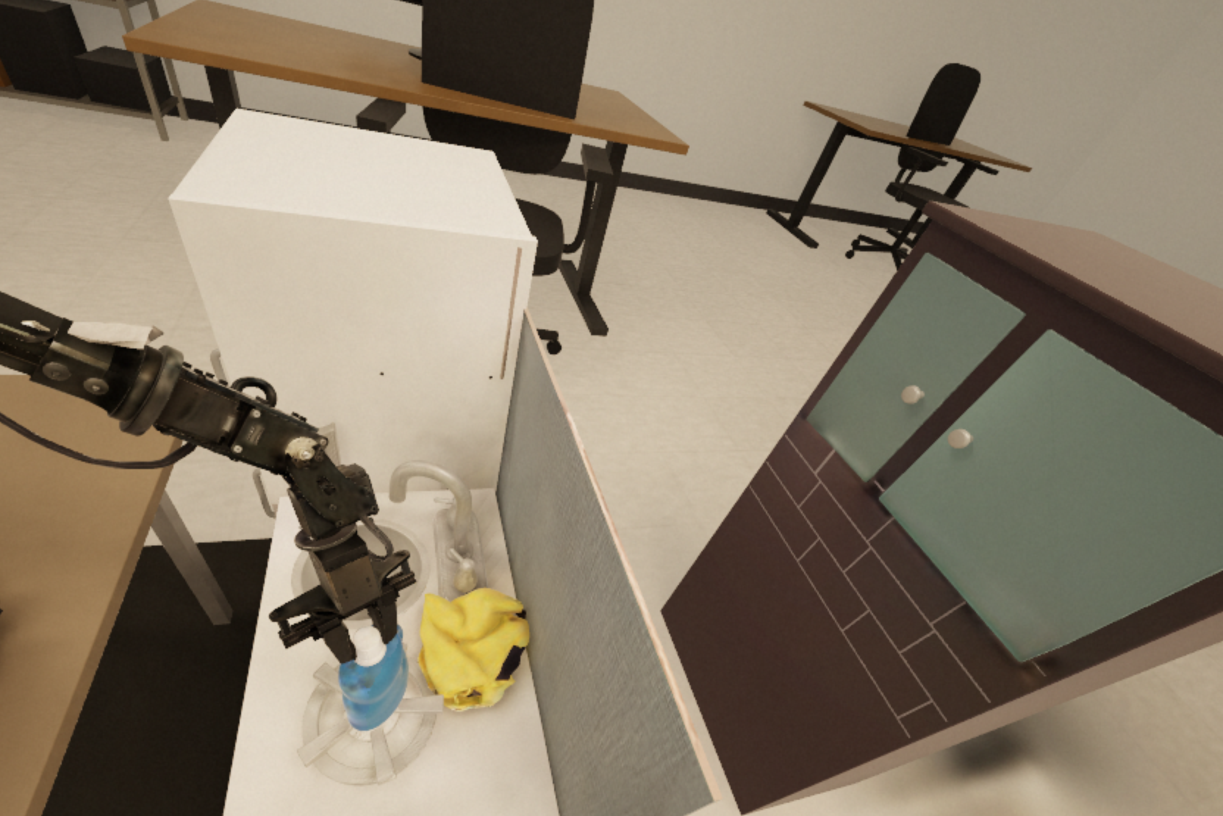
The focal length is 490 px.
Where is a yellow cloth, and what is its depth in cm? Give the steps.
Position in the image: (460, 635)
Opposite edges: (473, 591), (473, 707)
Apparent size = 707 - 591 = 116 px
Physical size ≈ 12.3 cm
Distance = focal length * physical size / apparent size = 490 * 12.3 / 116 = 52.0 cm
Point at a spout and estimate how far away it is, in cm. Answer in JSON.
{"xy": [437, 474], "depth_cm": 54.2}
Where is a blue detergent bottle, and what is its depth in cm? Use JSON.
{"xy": [372, 685], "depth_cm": 38.7}
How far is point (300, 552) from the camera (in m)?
0.621
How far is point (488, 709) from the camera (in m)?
0.539
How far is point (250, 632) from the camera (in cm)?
101.9
